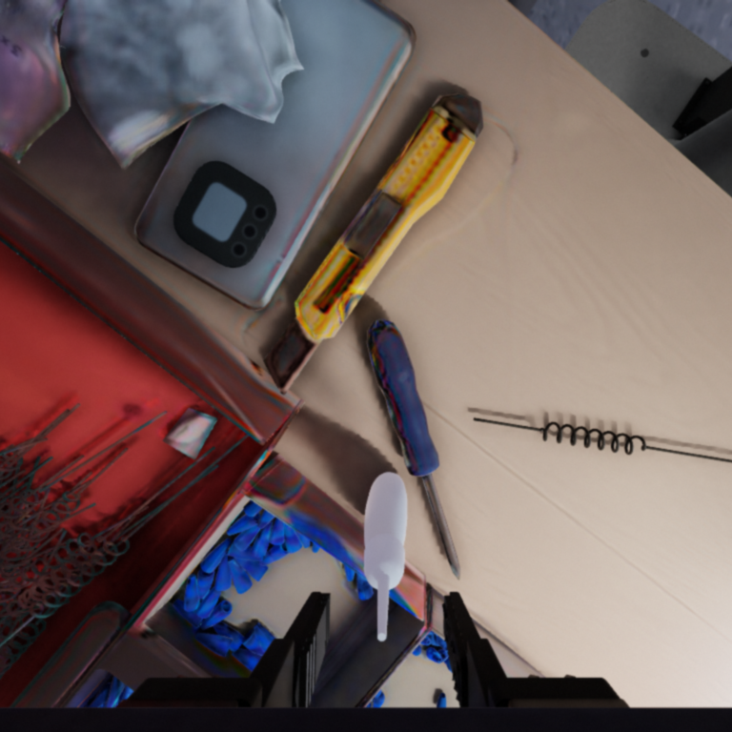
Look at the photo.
Q: What's the minimum gripper opening that fits around the yellow utility knife located at 338,295? In centimetres, please. No need to be exact. Leave out the unit.
A: 3
Q: Whats the length of the yellow utility knife located at 338,295
In centimetres, please. No need to be exact. Leave out the unit.
A: 18
Q: How far is it from the white glue bottle located at 392,511 over to the yellow utility knife located at 338,295? In centimetres, please. No need to be exact. Leave out the unit.
A: 11
Q: How far apart are the black spring wire located at 586,438 and the coiled metal wire located at 44,601 in real space, point to point? In centimetres, please. No need to be exact. Leave out the unit.
A: 31
